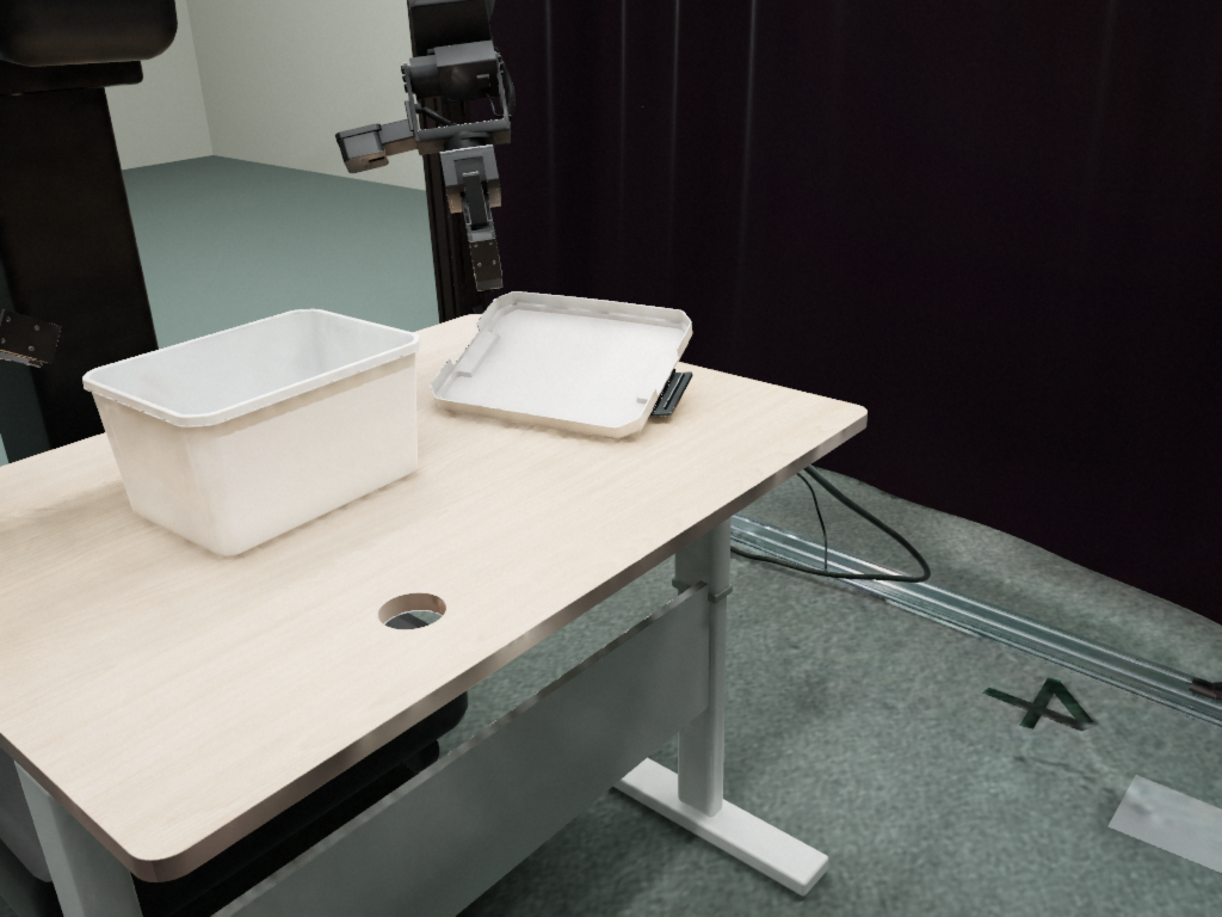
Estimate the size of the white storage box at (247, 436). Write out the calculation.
True size ≈ 25.4 cm
Endpoints: (120, 474), (416, 388)
Apparent size = √((416 − 120)² + (474 − 388)²) = 308 px
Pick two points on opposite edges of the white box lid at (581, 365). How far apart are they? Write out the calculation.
True size ≈ 25.8 cm
Endpoints: (464, 350), (690, 380)
Apparent size = √((690 − 464)² + (380 − 350)²) = 228 px
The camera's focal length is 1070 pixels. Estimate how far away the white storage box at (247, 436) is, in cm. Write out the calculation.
Depth = focal length × true size ÷ apparent size = 1070 × 25.4 ÷ 308 = 88.2 cm
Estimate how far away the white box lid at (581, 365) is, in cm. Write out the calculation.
Depth = focal length × true size ÷ apparent size = 1070 × 25.8 ÷ 228 = 121.1 cm
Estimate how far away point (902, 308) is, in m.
2.187
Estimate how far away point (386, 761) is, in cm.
137.1
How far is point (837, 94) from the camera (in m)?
2.174
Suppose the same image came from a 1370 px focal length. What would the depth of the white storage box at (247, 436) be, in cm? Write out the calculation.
Depth = focal length × true size ÷ apparent size = 1370 × 25.4 ÷ 308 = 113.0 cm
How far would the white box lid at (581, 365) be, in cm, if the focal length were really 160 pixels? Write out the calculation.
Depth = focal length × true size ÷ apparent size = 160 × 25.8 ÷ 228 = 18.1 cm
